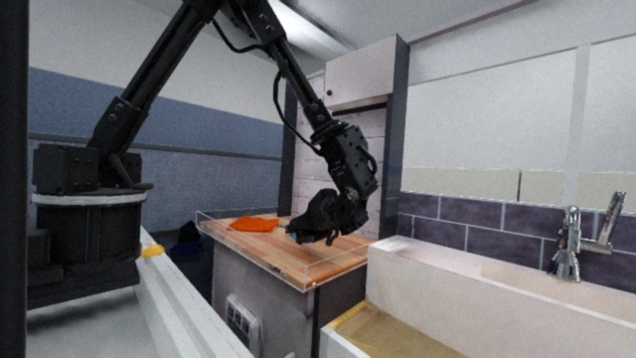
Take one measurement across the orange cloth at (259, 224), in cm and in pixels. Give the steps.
Actual span: about 10.9 cm
Endpoints: (231, 222), (275, 226)
Apparent span = sqrt((275 - 231)^2 + (226 - 222)^2) = 44 px
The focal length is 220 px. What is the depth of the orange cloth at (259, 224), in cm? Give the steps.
Distance from the camera = focal length * actual span / apparent span = 220 * 10.9 / 44 = 54.5 cm
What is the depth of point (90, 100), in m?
0.47
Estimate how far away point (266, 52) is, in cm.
26.0
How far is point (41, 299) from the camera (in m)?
0.21
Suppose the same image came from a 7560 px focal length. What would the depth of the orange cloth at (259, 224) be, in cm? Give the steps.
Distance from the camera = focal length * actual span / apparent span = 7560 * 10.9 / 44 = 1872.8 cm
